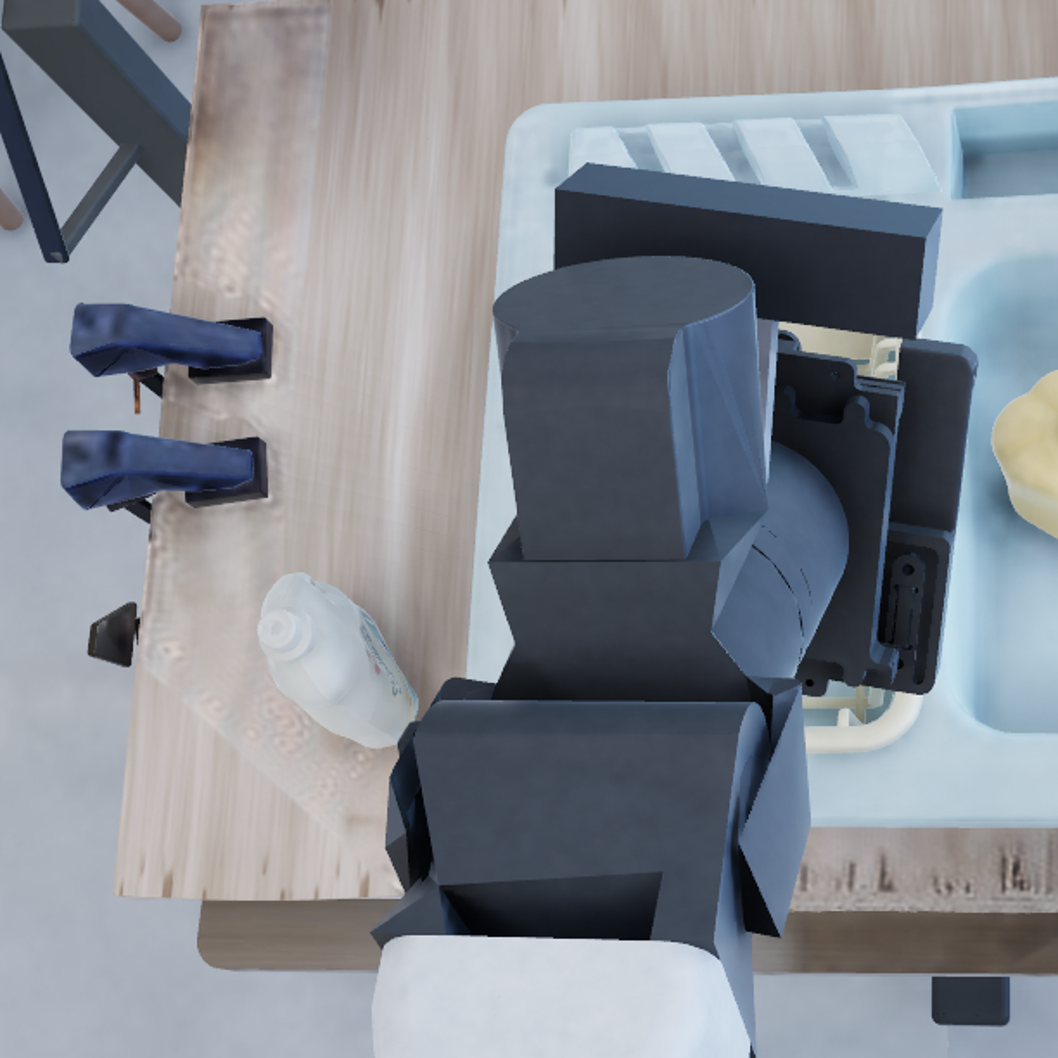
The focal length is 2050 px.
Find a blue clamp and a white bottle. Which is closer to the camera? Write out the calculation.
Blue clamp: at (235, 358), depth ~ 81.9 cm
White bottle: at (358, 685), depth ~ 73.8 cm
Compare the depths: 73.8 < 81.9
Closer to the camera: white bottle
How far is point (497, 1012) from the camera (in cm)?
37.2
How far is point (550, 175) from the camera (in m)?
0.742
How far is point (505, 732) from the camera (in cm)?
40.7
